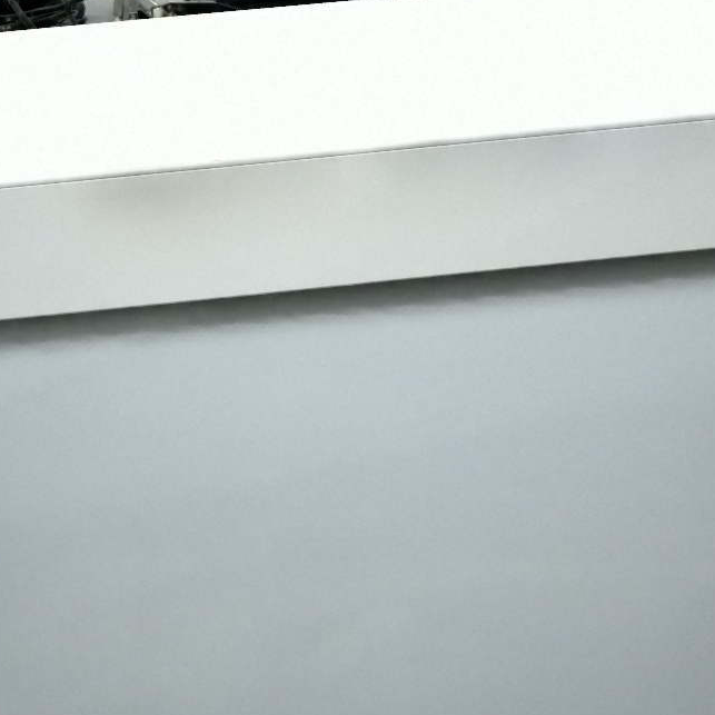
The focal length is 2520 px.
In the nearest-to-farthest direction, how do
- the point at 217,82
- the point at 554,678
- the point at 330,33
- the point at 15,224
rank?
the point at 15,224
the point at 554,678
the point at 217,82
the point at 330,33

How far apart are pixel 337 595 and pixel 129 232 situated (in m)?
0.147

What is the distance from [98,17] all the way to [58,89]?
4.773 ft

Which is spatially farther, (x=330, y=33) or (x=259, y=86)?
(x=330, y=33)

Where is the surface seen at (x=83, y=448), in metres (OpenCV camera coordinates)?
(-0.091, 0.030, 0.841)

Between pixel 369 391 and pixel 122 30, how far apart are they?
1.007ft

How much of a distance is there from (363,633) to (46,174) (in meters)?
0.193

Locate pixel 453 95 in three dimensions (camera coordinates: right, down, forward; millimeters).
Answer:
(34, -93, 893)

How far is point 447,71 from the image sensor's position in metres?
0.938

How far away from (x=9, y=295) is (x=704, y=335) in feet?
0.766

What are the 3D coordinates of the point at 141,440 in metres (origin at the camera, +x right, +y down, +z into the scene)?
(-0.072, 0.028, 0.842)

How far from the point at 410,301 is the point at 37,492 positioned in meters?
0.140

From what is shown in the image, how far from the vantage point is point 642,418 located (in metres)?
0.860

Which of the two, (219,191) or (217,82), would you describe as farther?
(217,82)

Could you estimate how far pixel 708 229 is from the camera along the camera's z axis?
0.838 meters

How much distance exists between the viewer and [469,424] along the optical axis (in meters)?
0.853

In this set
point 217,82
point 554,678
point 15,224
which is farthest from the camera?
point 217,82

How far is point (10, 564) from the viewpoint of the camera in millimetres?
849

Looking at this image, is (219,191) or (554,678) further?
(554,678)

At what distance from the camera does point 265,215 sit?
2.694 feet

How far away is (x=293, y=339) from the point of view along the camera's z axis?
0.839m

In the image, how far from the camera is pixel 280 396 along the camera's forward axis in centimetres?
84.3

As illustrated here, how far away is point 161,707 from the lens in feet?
2.851
